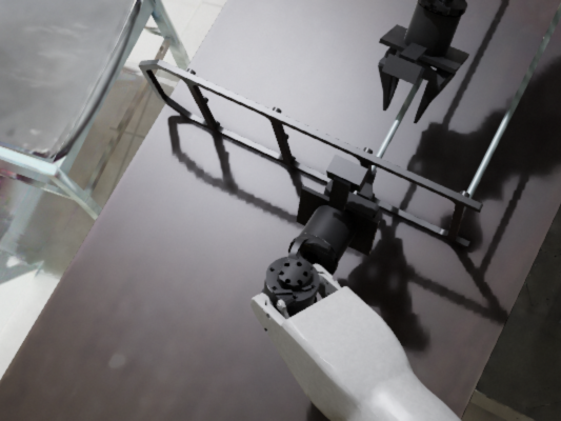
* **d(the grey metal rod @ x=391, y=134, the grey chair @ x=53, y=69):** 0.87 meters.
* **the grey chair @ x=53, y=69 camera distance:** 1.69 meters.
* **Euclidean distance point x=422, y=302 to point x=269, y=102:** 0.37 meters.
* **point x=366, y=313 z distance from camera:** 0.89 meters.
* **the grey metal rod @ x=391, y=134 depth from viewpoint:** 1.10 meters.
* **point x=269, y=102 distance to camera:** 1.23 meters.
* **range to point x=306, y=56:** 1.25 meters.
